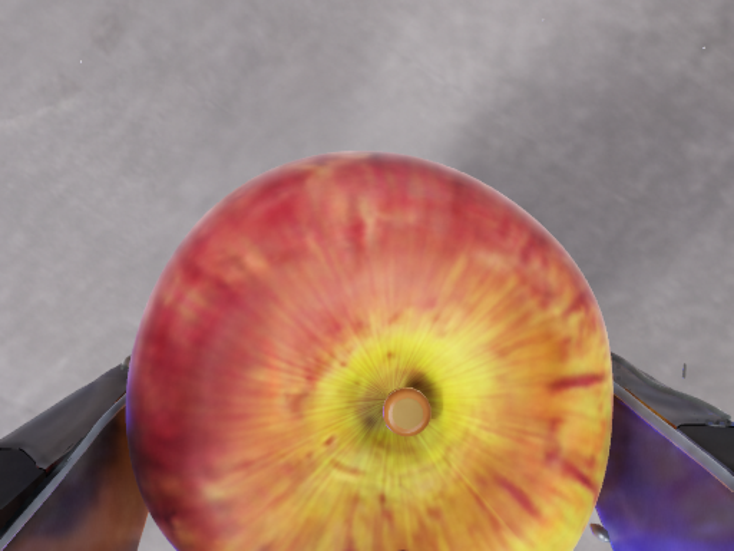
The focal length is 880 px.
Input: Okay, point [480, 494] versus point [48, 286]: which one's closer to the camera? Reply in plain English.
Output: Should be point [480, 494].
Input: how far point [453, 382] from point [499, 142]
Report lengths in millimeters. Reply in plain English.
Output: I'd say 145 mm.
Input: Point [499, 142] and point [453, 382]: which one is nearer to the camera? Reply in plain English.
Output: Looks like point [453, 382].
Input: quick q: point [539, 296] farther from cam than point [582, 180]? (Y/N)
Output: N
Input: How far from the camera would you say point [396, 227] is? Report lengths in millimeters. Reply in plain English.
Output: About 104 mm from the camera.
